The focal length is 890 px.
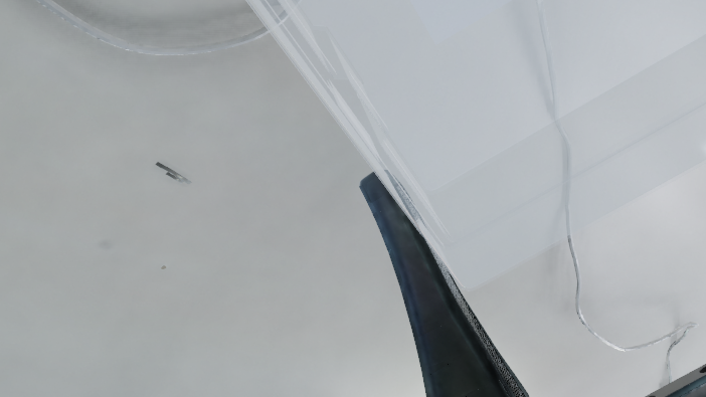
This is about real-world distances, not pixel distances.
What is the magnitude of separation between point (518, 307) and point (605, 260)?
0.165 ft

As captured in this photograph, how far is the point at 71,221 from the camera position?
0.26 meters

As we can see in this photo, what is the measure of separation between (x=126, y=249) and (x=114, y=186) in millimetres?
30

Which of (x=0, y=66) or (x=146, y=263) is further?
(x=146, y=263)

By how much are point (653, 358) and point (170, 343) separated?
0.39 metres

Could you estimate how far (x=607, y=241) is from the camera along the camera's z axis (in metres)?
0.43

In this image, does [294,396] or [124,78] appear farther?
[294,396]

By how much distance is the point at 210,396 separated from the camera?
36.9 centimetres

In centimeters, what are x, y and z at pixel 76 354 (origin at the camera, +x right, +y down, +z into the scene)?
(-9.5, 5.4, 30.5)

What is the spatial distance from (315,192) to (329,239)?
3.0 cm

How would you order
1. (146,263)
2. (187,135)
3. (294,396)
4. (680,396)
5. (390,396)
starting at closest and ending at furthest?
(680,396)
(187,135)
(146,263)
(294,396)
(390,396)

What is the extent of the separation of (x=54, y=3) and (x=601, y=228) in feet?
0.96

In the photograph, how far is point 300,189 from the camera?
11.57 inches

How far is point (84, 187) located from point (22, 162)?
2.1cm

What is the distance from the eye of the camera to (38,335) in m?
0.29

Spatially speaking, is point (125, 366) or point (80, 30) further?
point (125, 366)

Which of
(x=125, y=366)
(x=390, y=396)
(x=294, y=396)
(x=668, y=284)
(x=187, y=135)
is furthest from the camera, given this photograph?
(x=668, y=284)

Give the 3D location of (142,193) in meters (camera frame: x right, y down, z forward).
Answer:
(-0.062, -0.001, 0.261)

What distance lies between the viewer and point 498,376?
7.29 inches

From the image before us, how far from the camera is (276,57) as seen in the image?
0.805ft

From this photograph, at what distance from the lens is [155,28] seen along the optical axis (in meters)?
0.22

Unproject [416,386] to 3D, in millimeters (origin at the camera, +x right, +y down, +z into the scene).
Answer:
(33, 96, 458)

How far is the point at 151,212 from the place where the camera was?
0.27 metres
